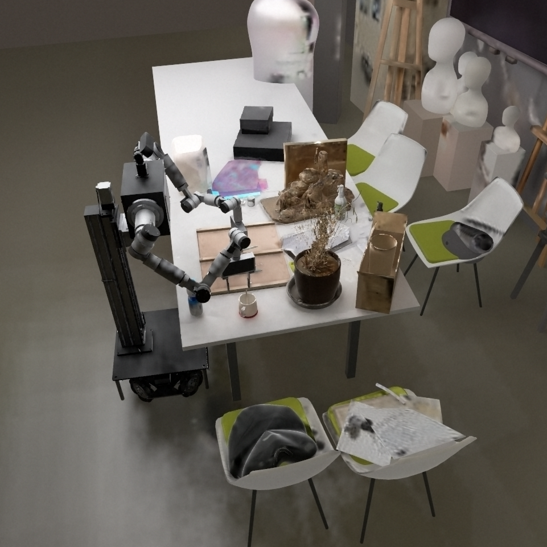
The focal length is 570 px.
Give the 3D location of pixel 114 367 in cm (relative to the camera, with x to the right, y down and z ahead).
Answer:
(-85.2, 50.5, 305.9)

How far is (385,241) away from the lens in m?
2.759

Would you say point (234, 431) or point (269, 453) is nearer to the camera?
point (269, 453)

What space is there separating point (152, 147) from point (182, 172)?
1.063m

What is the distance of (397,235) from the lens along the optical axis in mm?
2893

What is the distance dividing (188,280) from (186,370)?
0.796m

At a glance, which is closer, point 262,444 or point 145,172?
point 262,444

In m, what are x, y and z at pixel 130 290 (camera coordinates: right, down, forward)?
(-0.734, 0.088, 2.945)

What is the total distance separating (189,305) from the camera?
2726 millimetres

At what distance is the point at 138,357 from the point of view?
3.114 m

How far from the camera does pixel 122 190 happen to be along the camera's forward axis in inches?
97.25

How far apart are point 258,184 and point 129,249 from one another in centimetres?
150.7

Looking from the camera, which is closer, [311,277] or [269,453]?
[269,453]

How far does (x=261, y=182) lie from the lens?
369.9cm

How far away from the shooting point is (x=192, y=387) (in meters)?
3.257

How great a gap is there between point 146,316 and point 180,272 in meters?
1.071

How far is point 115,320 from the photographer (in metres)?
3.015
